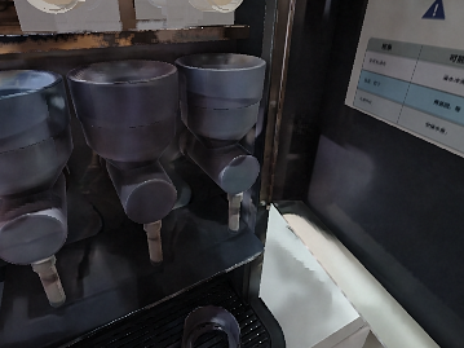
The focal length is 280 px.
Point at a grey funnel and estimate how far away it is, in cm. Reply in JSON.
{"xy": [129, 139], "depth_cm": 20.2}
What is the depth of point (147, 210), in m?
0.225
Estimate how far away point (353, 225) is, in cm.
25.1
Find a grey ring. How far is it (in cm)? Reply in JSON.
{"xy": [202, 321], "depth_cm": 36.1}
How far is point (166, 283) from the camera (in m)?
0.260
